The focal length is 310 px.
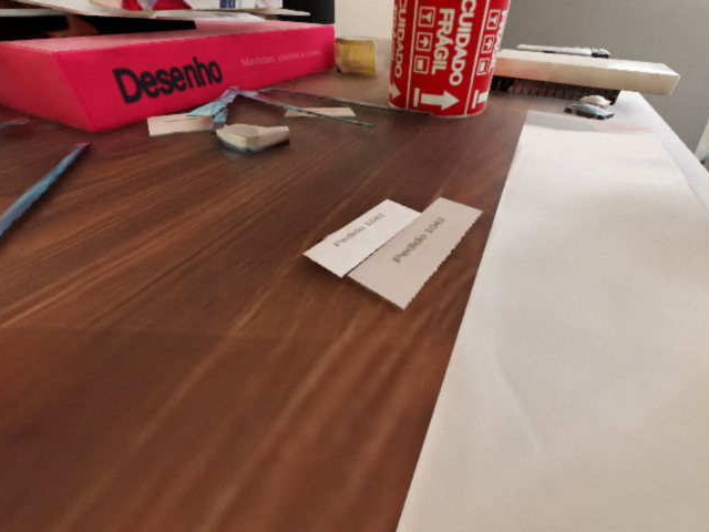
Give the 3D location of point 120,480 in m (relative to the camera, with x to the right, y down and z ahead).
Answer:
(-0.049, 0.046, 0.070)

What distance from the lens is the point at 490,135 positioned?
0.235 m

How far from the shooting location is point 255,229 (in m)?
0.141

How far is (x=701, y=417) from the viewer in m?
0.071

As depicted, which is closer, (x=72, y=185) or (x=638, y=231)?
(x=638, y=231)

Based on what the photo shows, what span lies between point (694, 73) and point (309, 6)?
3.789ft

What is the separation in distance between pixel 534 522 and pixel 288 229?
0.406 feet

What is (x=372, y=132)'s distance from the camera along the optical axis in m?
0.239

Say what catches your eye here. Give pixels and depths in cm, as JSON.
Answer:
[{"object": "beige paper label", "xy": [419, 254], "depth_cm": 12.3}, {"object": "small white label", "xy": [348, 242], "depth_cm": 12.6}, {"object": "small off-white block", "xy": [248, 137], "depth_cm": 19.9}, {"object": "light blue strip", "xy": [45, 180], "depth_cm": 16.9}, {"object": "white crayon box", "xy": [620, 72], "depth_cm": 27.8}, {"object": "small yellowish cylinder", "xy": [348, 53], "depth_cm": 38.7}]

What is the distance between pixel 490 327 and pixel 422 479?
0.049 m

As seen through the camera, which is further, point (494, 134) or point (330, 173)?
point (494, 134)

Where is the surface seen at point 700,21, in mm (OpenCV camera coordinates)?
(989, -696, 800)

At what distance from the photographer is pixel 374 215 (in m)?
0.141

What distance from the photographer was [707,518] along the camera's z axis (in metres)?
0.057

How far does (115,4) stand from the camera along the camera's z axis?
0.763 feet

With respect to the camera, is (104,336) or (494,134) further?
(494,134)

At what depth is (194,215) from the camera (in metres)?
0.150
